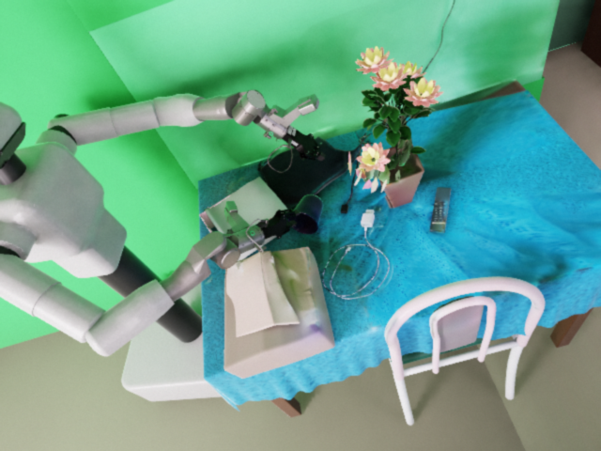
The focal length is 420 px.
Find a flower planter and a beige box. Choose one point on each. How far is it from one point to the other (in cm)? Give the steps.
Flower planter: pixel (405, 178), depth ≈ 117.5 cm
Beige box: pixel (276, 334), depth ≈ 105.0 cm
Gap across the image ≈ 53.8 cm
Depth gap = 117.5 - 105.0 = 12.5 cm
Straight-line distance = √(gap across the image² + depth gap²) = √(53.8² + 12.5²) = 55.2 cm
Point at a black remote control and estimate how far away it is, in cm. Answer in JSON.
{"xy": [441, 199], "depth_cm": 126.6}
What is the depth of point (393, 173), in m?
1.22
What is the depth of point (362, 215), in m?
1.30
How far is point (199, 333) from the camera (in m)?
1.76
